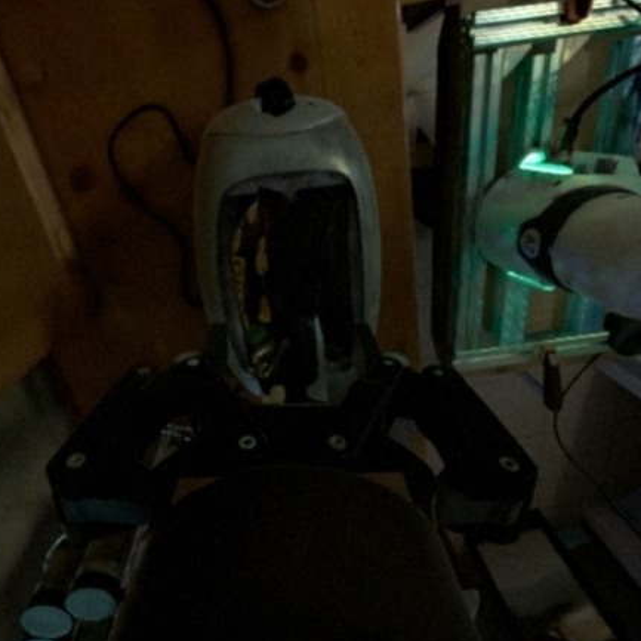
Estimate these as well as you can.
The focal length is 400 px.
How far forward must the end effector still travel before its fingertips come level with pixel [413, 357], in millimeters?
279 millimeters
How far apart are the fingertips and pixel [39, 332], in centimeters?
29.7 centimeters
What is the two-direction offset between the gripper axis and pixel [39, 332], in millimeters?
left 242 millimeters, down 79 millimeters
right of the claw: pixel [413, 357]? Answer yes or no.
yes
